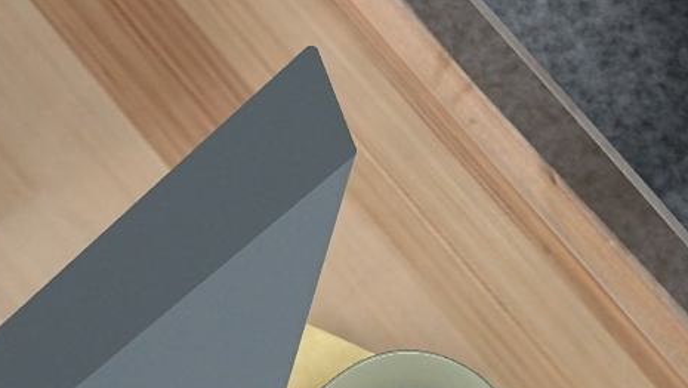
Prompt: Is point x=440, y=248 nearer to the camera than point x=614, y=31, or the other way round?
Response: point x=440, y=248

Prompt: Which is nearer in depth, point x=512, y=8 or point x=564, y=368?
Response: point x=564, y=368

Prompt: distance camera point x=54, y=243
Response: around 67.3cm

